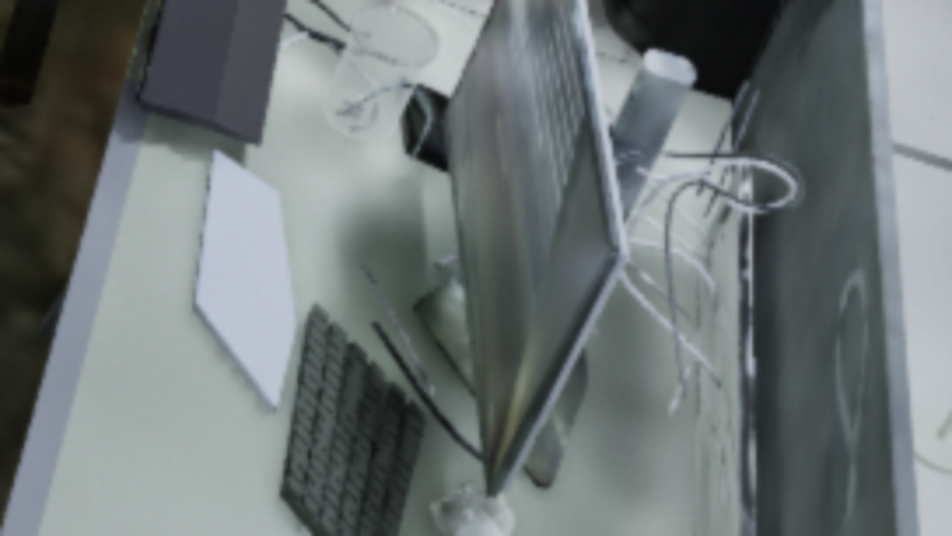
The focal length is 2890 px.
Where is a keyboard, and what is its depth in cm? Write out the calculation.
Pixel: (355, 404)
Edges: (287, 446), (414, 465)
Size in pixels = √((414 − 287)² + (465 − 446)²) = 128 px
Real size ≈ 13.7 cm
Depth = focal length × real size / size in pixels = 2890 × 13.7 / 128 = 309.3 cm
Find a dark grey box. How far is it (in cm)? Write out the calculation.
Pixel: (215, 71)
Edges: (157, 31), (275, 61)
Size in pixels = √((275 − 157)² + (61 − 31)²) = 122 px
Real size ≈ 14.8 cm
Depth = focal length × real size / size in pixels = 2890 × 14.8 / 122 = 350.6 cm
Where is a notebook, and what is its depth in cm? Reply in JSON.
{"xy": [264, 331], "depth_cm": 312.3}
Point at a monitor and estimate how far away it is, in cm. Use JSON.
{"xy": [526, 338], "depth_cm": 289.1}
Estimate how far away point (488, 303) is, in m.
3.046
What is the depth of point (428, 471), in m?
3.060
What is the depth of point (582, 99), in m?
2.882
